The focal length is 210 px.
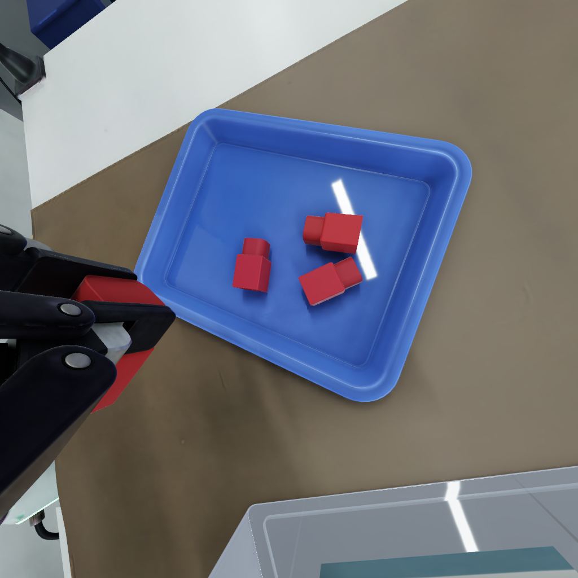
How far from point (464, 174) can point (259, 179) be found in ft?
0.726

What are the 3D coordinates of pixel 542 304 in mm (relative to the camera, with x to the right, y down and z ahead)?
(237, 15, 198)

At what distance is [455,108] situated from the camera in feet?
0.766

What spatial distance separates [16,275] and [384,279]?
25.1 centimetres

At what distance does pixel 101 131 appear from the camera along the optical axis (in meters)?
0.369

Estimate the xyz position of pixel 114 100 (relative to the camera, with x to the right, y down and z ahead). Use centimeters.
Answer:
(-30.4, -32.8, 36.9)

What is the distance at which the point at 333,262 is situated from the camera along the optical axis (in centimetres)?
24.5

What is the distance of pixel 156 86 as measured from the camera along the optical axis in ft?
1.143

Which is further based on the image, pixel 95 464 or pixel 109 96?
pixel 109 96

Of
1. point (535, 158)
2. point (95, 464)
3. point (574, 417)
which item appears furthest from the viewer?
point (95, 464)

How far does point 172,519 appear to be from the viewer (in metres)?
0.268

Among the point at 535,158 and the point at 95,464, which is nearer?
the point at 535,158

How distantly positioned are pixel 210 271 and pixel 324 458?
0.258 m

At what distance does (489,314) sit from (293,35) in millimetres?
432

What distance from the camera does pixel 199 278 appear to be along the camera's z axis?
28.6 centimetres

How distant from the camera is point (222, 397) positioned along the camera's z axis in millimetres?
264

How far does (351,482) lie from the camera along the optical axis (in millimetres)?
223
